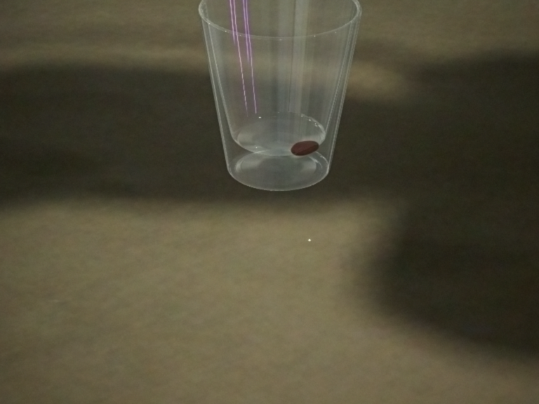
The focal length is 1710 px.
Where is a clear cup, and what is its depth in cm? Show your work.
Location: (281, 148)
Edge pixels: (214, 95), (345, 95)
Size in the image = 345 − 214 = 131 px
Actual size ≈ 6.1 cm
Depth = focal length × actual size ÷ size in the image = 1710 × 6.1 ÷ 131 = 79.6 cm
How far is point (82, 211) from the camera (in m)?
0.792
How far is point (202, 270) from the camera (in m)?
0.744
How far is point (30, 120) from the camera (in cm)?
87.9
